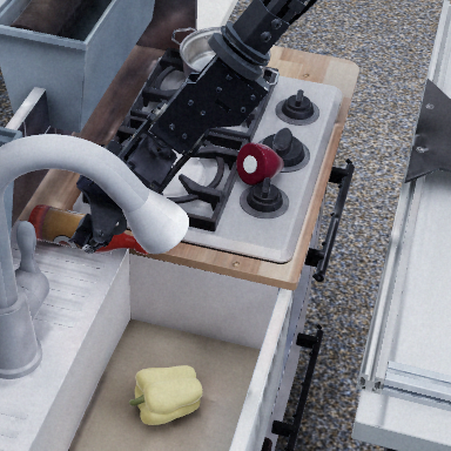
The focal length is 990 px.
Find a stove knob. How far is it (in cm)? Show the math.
Position in the image: (260, 201)
Endpoints: (255, 185), (274, 211)
Apparent size = sqrt((274 - 255)**2 + (211 - 185)**2) = 32 px
Physical size ~ 3.2 cm
Distance from the camera = focal length * physical size / apparent size = 990 * 3.2 / 32 = 99.0 cm
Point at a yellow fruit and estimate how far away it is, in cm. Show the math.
Position in the image: (165, 388)
Endpoints: (135, 397), (203, 392)
Apparent size = sqrt((203 - 135)**2 + (397 - 392)**2) = 68 px
Physical size ~ 6.1 cm
Distance from the camera = focal length * physical size / apparent size = 990 * 6.1 / 68 = 88.8 cm
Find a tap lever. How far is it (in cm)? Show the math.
Position in the image: (34, 281)
Endpoints: (17, 226), (36, 297)
Apparent size = sqrt((36 - 17)**2 + (297 - 226)**2) = 73 px
Physical size ~ 6.1 cm
Distance from the camera = focal length * physical size / apparent size = 990 * 6.1 / 73 = 82.7 cm
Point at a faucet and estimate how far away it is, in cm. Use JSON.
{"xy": [154, 234], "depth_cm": 70.9}
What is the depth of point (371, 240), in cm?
173.8
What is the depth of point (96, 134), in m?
1.054
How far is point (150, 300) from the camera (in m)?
0.977
